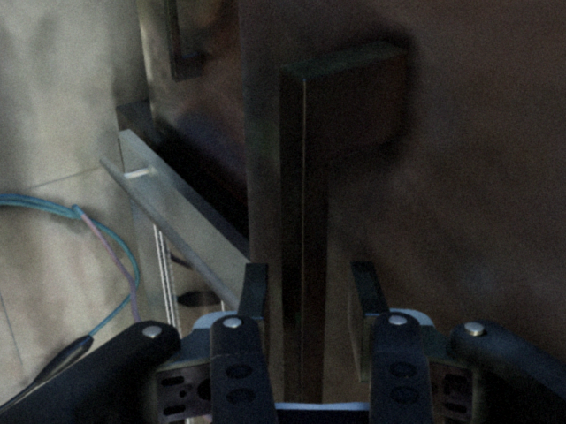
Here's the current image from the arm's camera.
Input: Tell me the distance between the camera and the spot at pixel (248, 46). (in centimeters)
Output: It's roughly 23.1 centimeters from the lens.
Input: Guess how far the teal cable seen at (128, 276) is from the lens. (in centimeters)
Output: 93.8 centimeters.
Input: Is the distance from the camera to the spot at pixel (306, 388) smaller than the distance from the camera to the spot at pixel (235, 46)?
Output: Yes
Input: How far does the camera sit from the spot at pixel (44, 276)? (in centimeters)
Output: Approximately 102.3 centimeters.
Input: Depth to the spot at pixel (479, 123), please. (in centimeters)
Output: Around 15.2 centimeters.
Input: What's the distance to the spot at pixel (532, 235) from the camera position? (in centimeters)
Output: 15.0 centimeters, roughly.
